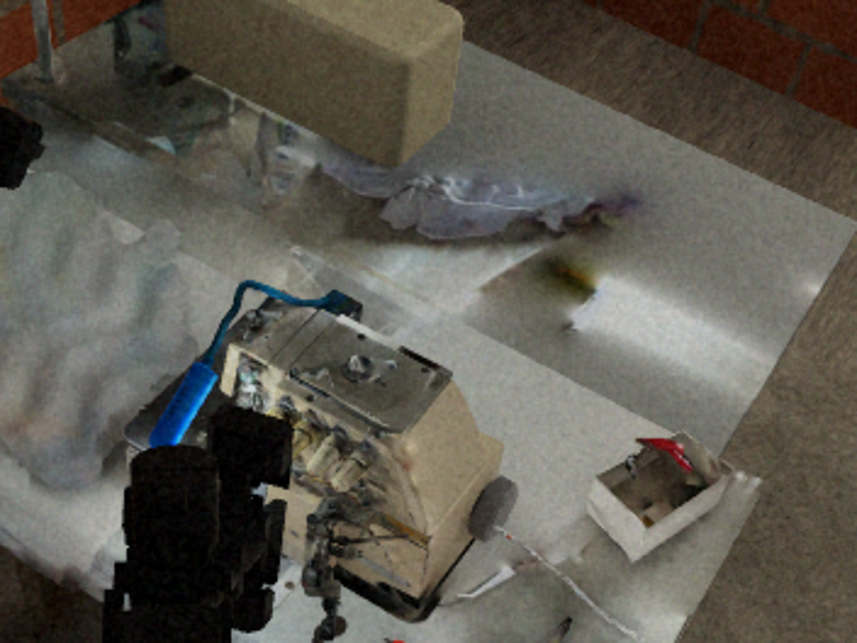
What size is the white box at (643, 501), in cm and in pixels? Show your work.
Actual size ≈ 14.5 cm
Edge pixels: (608, 535), (703, 446)
Apparent size = sqrt((703 - 608)^2 + (535 - 446)^2) = 130 px
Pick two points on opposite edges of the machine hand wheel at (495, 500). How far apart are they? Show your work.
Actual size ≈ 6.3 cm
Edge pixels: (477, 538), (506, 479)
Apparent size = sqrt((506 - 477)^2 + (538 - 479)^2) = 66 px
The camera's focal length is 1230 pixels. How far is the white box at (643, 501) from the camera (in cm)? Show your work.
Distance from the camera = focal length * actual size / apparent size = 1230 * 14.5 / 130 = 137.2 cm
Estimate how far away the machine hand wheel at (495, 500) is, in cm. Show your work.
Distance from the camera = focal length * actual size / apparent size = 1230 * 6.3 / 66 = 117.4 cm
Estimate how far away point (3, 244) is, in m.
1.414
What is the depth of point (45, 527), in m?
1.184
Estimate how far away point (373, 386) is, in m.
1.093
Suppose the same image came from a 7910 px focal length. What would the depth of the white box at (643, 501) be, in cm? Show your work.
Distance from the camera = focal length * actual size / apparent size = 7910 * 14.5 / 130 = 882.3 cm
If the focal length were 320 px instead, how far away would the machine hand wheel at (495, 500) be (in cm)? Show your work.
Distance from the camera = focal length * actual size / apparent size = 320 * 6.3 / 66 = 30.5 cm
